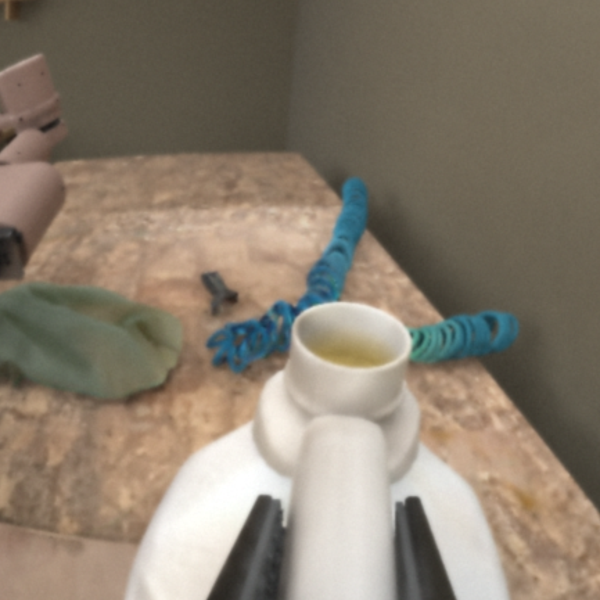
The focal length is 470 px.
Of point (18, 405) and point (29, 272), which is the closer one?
point (18, 405)

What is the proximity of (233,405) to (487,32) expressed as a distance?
0.739 meters

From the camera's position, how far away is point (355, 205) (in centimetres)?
100.2

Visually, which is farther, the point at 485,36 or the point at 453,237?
the point at 453,237

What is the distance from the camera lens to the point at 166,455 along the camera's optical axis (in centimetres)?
45.7

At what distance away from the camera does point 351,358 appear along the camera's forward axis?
7.51 inches

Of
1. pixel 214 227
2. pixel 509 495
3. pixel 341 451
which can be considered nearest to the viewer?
pixel 341 451

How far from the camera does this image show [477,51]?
2.384ft

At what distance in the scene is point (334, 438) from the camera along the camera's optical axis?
117 millimetres

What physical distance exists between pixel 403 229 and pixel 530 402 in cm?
58.8

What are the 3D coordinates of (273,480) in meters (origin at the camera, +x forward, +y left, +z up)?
(0.161, 0.011, -0.065)

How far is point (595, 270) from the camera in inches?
20.02

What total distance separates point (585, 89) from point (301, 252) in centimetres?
58.2

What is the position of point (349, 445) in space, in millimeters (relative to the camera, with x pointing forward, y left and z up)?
(114, -12, -37)

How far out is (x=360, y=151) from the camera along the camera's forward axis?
1.423 metres

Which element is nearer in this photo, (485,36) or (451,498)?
(451,498)

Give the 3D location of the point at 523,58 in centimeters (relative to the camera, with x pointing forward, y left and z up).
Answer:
(60.3, -34.0, 38.2)

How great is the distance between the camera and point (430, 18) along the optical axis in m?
0.887

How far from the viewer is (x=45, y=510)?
37.7 centimetres

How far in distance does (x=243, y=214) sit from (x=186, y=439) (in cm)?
68.2

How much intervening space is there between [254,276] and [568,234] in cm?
51.0

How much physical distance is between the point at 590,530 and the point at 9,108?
765 mm

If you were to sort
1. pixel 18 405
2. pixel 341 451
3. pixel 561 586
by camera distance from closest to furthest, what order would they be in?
pixel 341 451
pixel 561 586
pixel 18 405
